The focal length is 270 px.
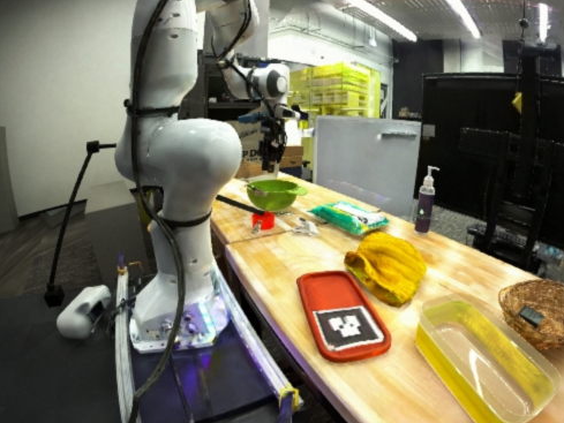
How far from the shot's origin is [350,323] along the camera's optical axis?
1.312 ft

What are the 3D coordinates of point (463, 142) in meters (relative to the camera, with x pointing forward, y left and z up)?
(1.252, -1.041, 0.409)

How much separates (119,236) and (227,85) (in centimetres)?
174.4

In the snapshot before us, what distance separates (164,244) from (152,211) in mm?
60

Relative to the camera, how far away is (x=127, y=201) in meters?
1.953

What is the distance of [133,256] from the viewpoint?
1997 millimetres

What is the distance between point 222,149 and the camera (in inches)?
13.67

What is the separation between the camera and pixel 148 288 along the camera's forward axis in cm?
45.6

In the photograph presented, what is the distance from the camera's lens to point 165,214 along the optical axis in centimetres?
38.4

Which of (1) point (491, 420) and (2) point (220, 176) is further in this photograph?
(2) point (220, 176)

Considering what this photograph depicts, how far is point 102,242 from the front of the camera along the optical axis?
1801 millimetres

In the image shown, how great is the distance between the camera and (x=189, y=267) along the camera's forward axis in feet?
1.402

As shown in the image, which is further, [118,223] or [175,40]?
[118,223]

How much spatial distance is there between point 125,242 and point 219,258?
1.118 meters

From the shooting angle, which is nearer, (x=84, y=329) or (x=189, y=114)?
(x=84, y=329)

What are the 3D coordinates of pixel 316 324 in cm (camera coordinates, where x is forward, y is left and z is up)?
(40.7, -5.4, -18.6)

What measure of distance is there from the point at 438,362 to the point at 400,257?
0.269m
